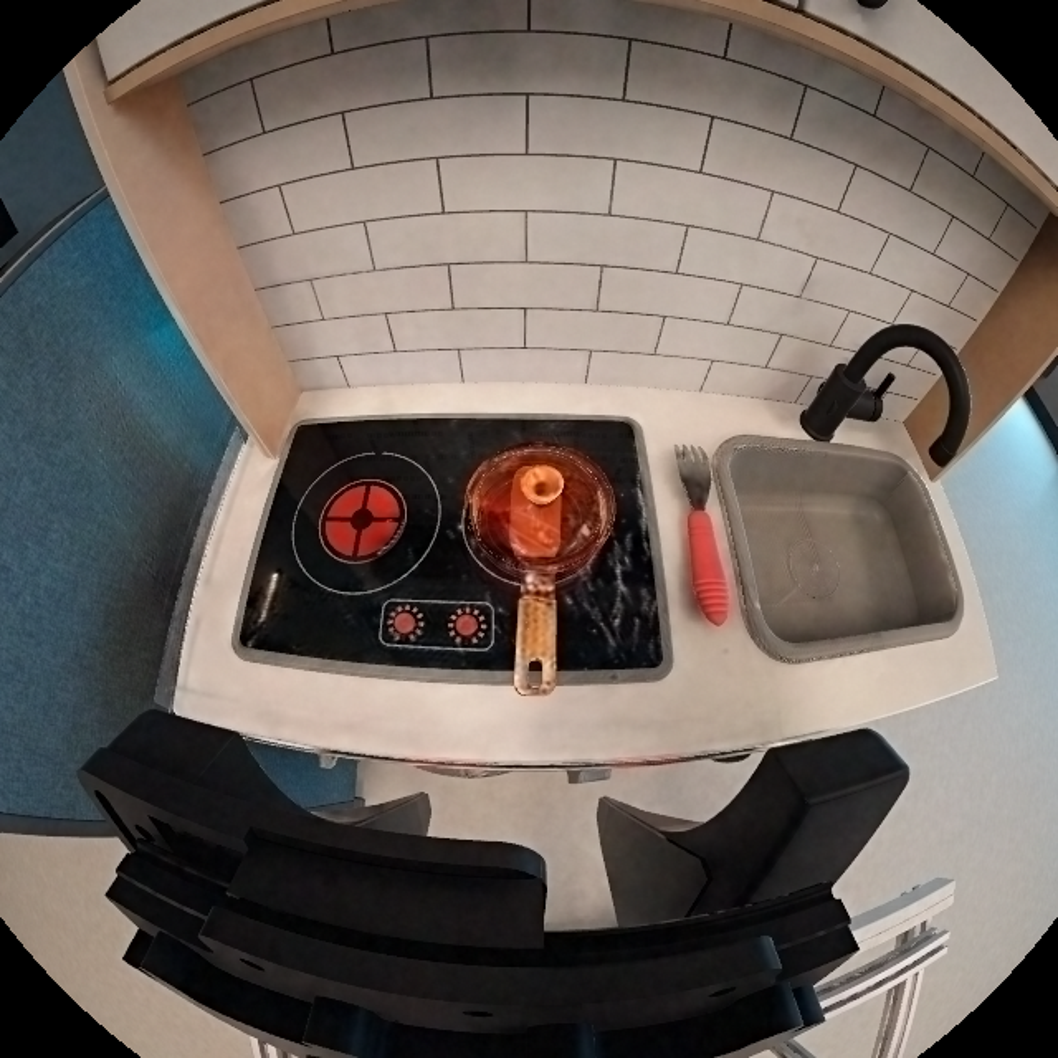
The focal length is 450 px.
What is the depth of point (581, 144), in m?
0.18
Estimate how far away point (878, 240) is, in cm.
19.8
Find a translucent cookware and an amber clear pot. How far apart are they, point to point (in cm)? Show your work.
Translucent cookware: at (505, 505), depth: about 24.8 cm
Amber clear pot: at (534, 627), depth: about 22.9 cm
Gap in the image plane: about 6.6 cm
Depth gap = 24.8 - 22.9 = 1.9 cm
Distance = sqrt(gap in the image plane^2 + depth gap^2) = sqrt(6.6^2 + 1.9^2) = 6.9 cm
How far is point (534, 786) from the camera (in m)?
0.79
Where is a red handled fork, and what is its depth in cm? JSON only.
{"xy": [705, 579], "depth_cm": 26.0}
